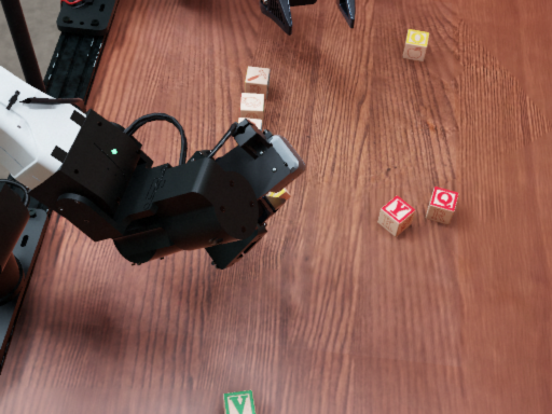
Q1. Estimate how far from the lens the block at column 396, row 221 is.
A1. around 98.5 cm

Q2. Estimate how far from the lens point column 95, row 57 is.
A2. around 113.5 cm

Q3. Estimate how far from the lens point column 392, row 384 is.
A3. around 89.9 cm

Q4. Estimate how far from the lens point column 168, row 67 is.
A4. around 115.6 cm

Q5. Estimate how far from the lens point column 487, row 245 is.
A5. around 100.8 cm

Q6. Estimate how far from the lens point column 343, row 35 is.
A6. around 120.8 cm

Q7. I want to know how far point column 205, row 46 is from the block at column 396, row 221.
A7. around 39.3 cm

